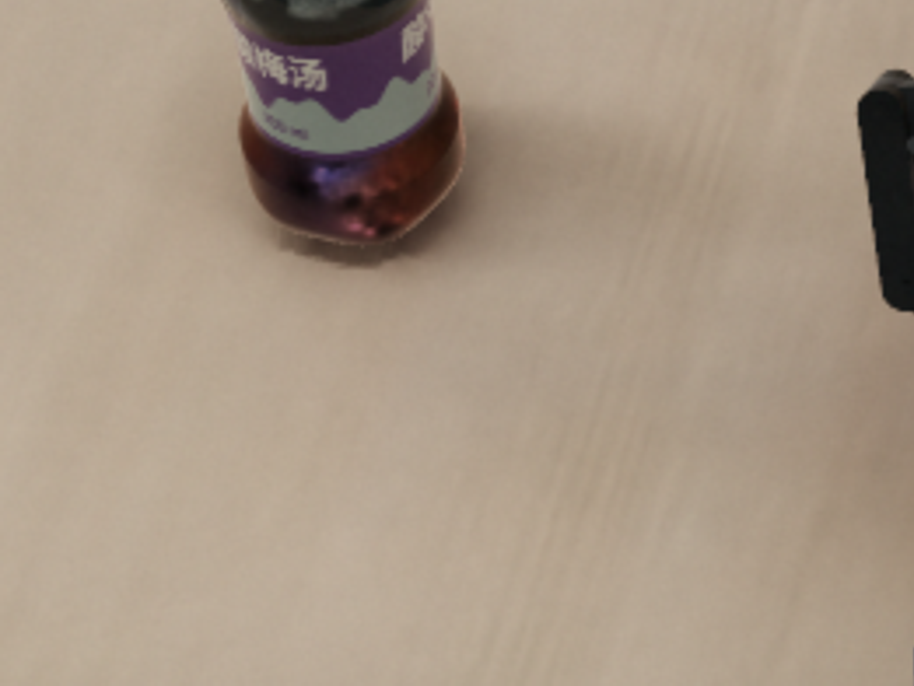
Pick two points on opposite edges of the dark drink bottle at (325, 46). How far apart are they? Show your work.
Physical span: about 5.5 cm
Opposite edges: (238, 60), (434, 30)
Span in pixels = sqrt((434 - 238)^2 + (60 - 30)^2) = 198 px
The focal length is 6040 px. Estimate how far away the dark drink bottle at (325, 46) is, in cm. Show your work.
Distance from the camera = focal length * physical span / span in pixels = 6040 * 5.5 / 198 = 167.8 cm
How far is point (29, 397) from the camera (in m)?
1.70
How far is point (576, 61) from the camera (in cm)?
178.6
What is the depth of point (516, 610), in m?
1.64
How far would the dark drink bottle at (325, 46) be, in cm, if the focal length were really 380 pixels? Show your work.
Distance from the camera = focal length * physical span / span in pixels = 380 * 5.5 / 198 = 10.6 cm
